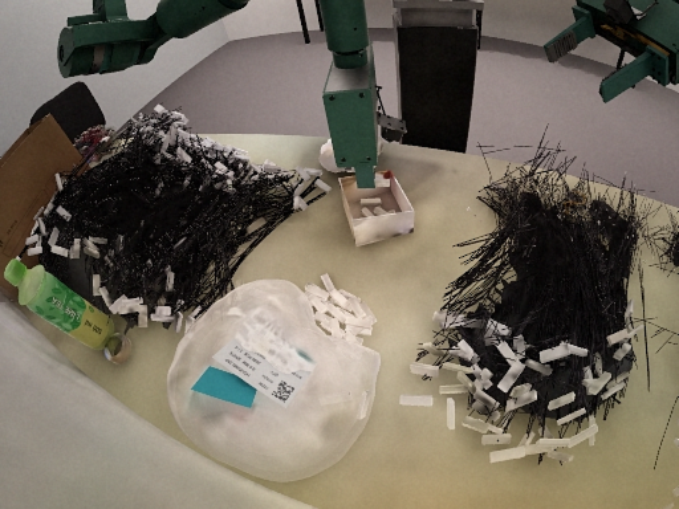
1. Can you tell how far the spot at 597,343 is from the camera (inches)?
It's about 12.1 in away.
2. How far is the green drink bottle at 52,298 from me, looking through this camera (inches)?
Depth: 12.9 in.
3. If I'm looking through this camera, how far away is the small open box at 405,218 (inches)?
Around 17.8 in.
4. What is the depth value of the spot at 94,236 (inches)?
I'd say 17.7 in.
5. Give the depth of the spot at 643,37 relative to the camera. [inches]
Roughly 6.9 in from the viewpoint.
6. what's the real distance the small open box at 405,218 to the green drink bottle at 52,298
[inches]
~20.1 in
